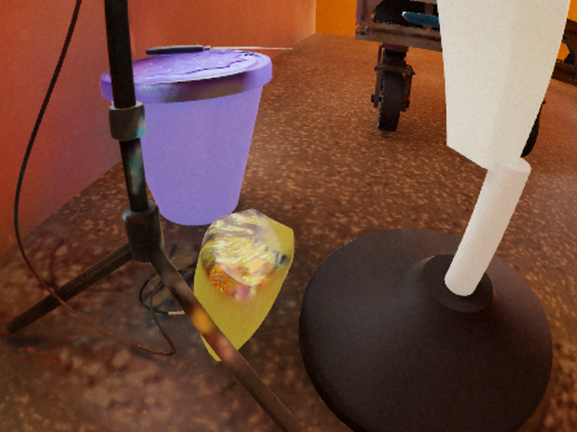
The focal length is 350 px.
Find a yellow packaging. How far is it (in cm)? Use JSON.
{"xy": [243, 268], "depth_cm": 26.5}
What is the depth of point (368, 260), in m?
0.368
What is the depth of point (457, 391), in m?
0.216
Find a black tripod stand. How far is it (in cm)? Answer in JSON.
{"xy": [145, 241], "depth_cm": 28.3}
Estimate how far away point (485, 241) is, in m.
0.233
